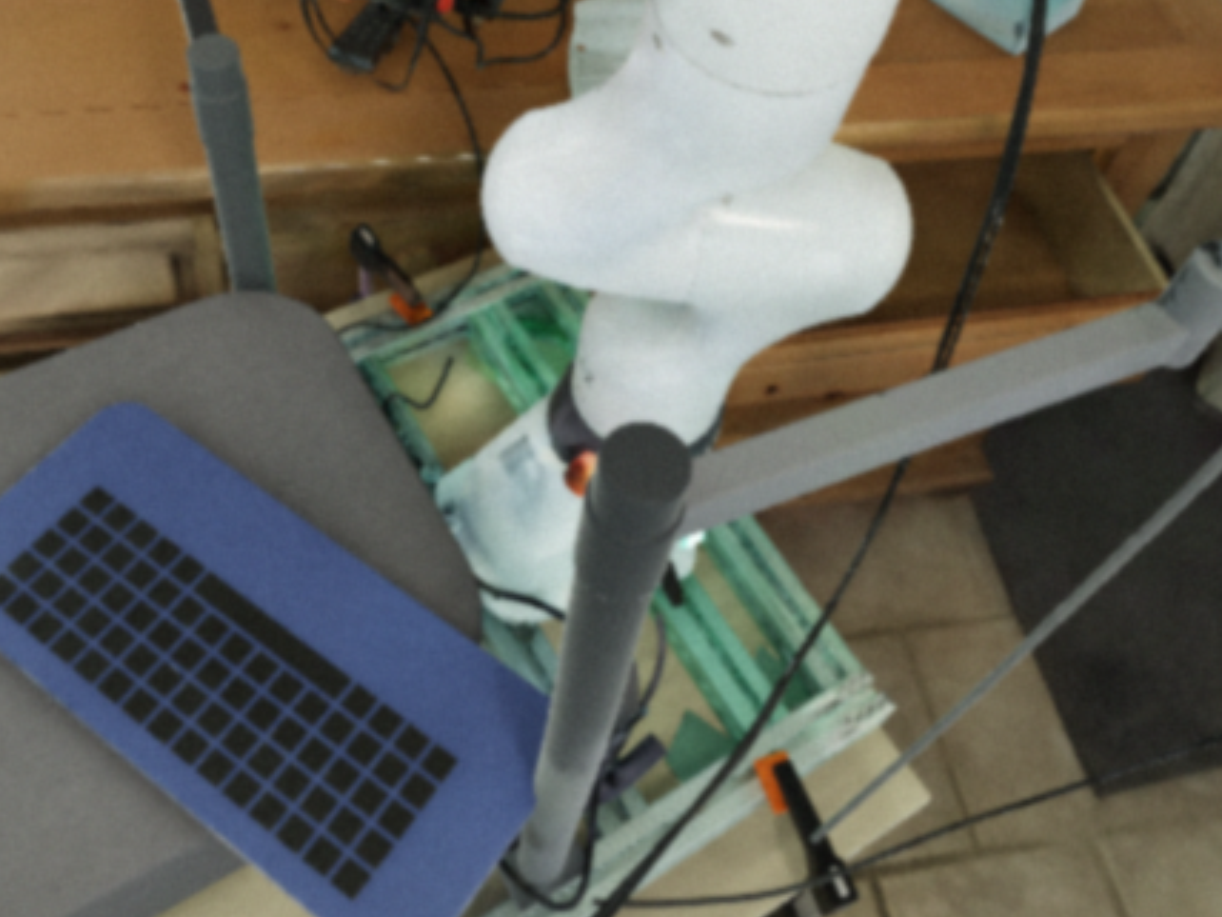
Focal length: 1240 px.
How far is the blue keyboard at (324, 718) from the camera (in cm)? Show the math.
Actual size: about 37.8 cm
Edge pixels: (31, 469), (496, 863)
Apparent size = sqrt((496 - 31)^2 + (863 - 469)^2) = 609 px
Distance from the camera = focal length * actual size / apparent size = 1240 * 37.8 / 609 = 77.0 cm
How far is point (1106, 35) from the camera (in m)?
1.28
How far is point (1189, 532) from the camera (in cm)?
192.6
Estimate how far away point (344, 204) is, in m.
1.20
